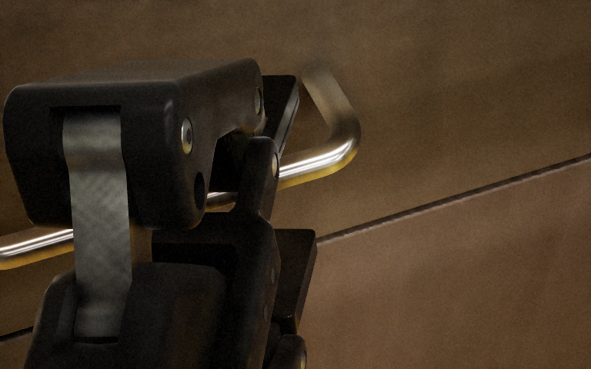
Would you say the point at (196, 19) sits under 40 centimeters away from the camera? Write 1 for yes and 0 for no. 1
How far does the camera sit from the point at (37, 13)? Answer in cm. ~24.8 centimeters
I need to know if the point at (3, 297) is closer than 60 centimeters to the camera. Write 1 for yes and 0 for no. 1
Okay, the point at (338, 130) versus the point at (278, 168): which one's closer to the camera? The point at (278, 168)
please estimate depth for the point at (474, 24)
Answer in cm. ~30.9 centimeters
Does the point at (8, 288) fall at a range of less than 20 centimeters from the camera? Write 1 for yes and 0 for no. 0
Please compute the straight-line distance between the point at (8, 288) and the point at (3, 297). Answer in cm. ~0.4 centimeters
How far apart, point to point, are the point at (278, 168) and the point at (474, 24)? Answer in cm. ~10.8 centimeters
